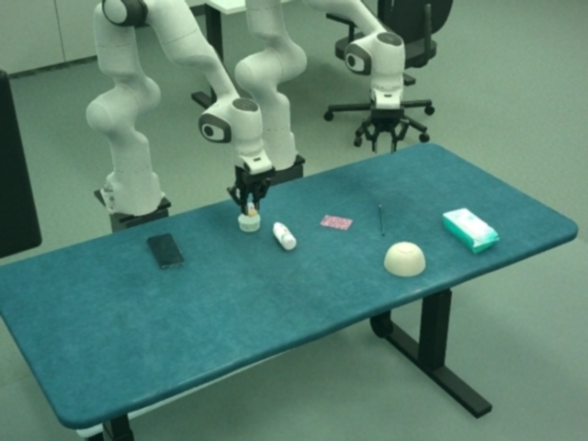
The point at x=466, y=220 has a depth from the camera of 7.9 ft.
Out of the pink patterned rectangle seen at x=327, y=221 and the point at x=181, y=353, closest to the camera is the point at x=181, y=353.
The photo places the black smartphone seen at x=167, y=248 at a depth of 7.8 ft.
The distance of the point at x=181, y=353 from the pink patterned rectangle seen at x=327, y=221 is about 2.3 ft.
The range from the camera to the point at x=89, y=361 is 6.5 ft.
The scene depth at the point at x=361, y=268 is 7.5 ft.
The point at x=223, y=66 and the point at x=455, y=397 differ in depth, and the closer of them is the point at x=223, y=66.
